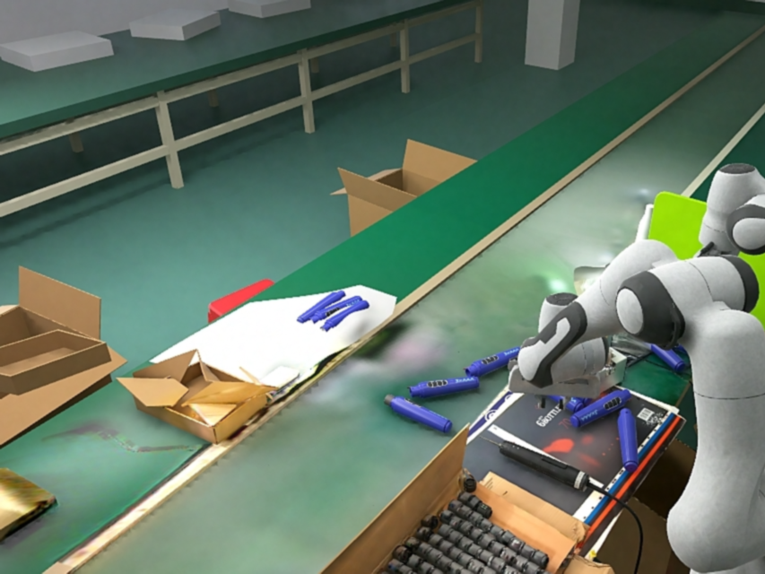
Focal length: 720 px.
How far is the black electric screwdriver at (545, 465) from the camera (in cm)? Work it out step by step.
Physical span ≈ 20.8 cm
Endpoints: (499, 443), (586, 484)
Span in pixels = √((586 - 499)² + (484 - 443)²) = 96 px
Distance from the camera = focal length × physical span / span in pixels = 720 × 20.8 / 96 = 156.0 cm
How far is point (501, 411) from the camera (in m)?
1.717
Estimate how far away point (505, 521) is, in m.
1.394
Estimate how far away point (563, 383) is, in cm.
155.8
